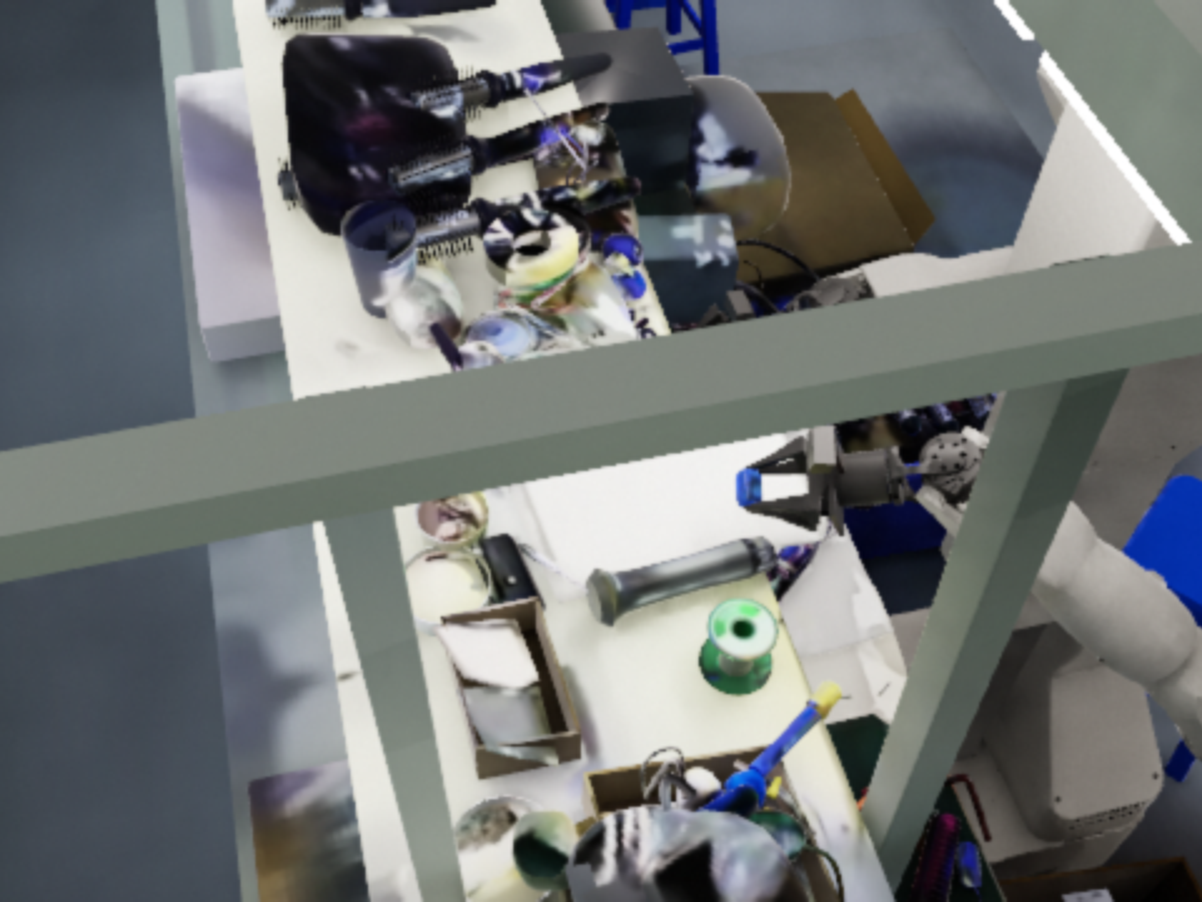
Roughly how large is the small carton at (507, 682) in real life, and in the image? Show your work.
Real size ≈ 17.5 cm
Edges: (485, 606), (533, 769)
Size in pixels = √((533 − 485)² + (769 − 606)²) = 170 px
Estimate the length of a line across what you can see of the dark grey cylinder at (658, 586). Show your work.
Real size ≈ 21.5 cm
Edges: (588, 601), (773, 562)
Size in pixels = √((773 − 588)² + (601 − 562)²) = 189 px
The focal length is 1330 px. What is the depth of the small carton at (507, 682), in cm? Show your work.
Distance = focal length × real size ÷ size in pixels = 1330 × 17.5 ÷ 170 = 136.9 cm
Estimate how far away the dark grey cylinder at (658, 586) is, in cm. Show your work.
Distance = focal length × real size ÷ size in pixels = 1330 × 21.5 ÷ 189 = 151.3 cm
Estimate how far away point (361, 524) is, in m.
0.71
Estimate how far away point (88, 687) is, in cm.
274.7
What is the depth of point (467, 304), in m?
1.78
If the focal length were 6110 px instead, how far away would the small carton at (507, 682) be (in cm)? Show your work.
Distance = focal length × real size ÷ size in pixels = 6110 × 17.5 ÷ 170 = 629.0 cm
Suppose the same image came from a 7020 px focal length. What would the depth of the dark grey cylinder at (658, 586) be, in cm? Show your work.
Distance = focal length × real size ÷ size in pixels = 7020 × 21.5 ÷ 189 = 798.6 cm
